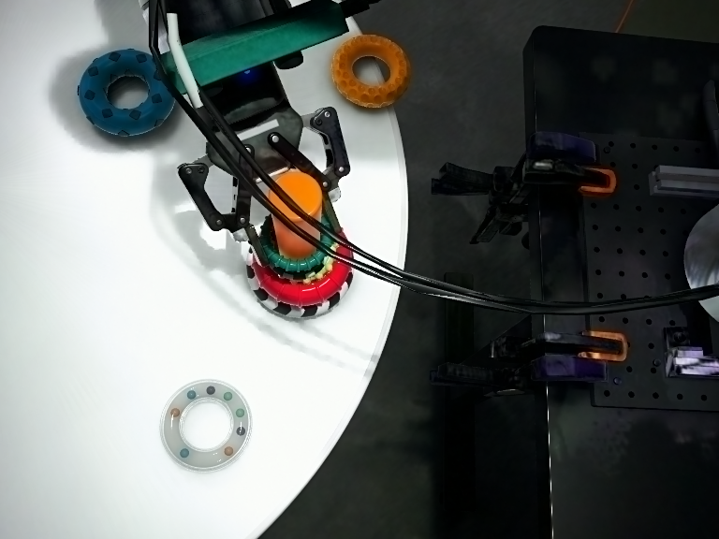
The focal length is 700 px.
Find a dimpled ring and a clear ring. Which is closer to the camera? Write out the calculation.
Dimpled ring: at (358, 45), depth ~ 76.1 cm
Clear ring: at (202, 393), depth ~ 63.5 cm
Depths: 63.5 < 76.1
Closer to the camera: clear ring
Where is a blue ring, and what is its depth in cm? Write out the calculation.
Position in the image: (161, 96)
Edges: (103, 54), (142, 132)
Size in the image = sqrt((142 - 103)**2 + (132 - 54)**2) = 87 px
True size ~ 9.4 cm
Depth = focal length * true size / size in the image = 700 * 9.4 / 87 = 75.6 cm
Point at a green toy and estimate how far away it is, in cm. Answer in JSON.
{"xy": [314, 258], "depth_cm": 59.6}
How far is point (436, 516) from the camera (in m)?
1.666
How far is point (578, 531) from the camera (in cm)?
66.9
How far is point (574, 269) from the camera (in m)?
0.748
